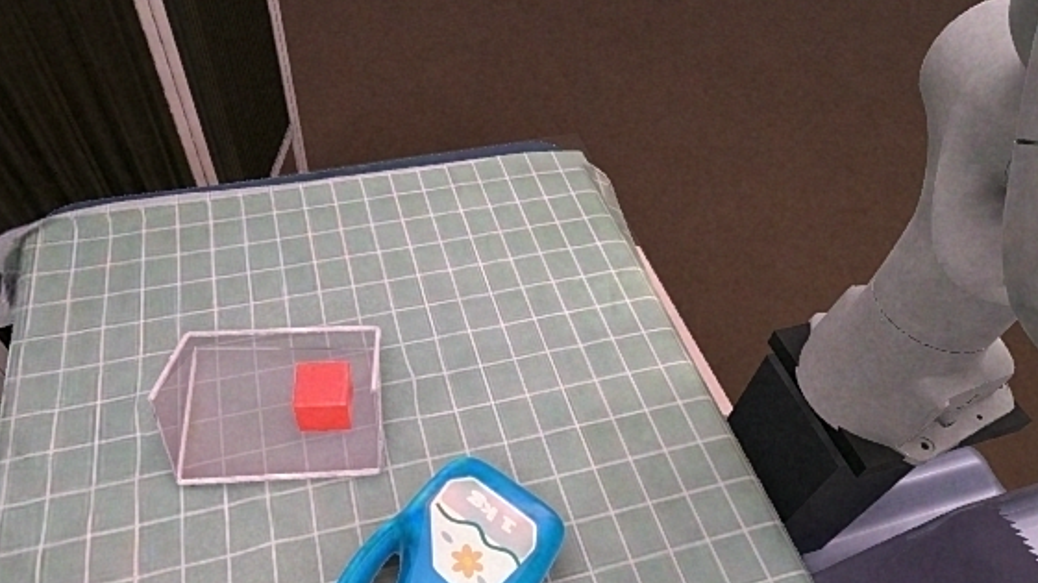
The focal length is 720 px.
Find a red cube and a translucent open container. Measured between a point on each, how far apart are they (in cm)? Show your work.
Red cube: at (317, 385), depth ≈ 68.4 cm
Translucent open container: at (224, 376), depth ≈ 74.1 cm
Offset in the image plane ≈ 10.9 cm
Depth offset = 74.1 − 68.4 = 5.7 cm
Total distance = √(offset in the image plane² + depth offset²) = √(10.9² + 5.7²) = 12.3 cm
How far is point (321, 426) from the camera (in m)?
0.700
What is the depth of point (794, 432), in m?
0.779
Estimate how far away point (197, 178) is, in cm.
133.0
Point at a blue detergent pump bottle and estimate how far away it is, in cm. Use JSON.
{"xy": [478, 550], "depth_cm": 56.9}
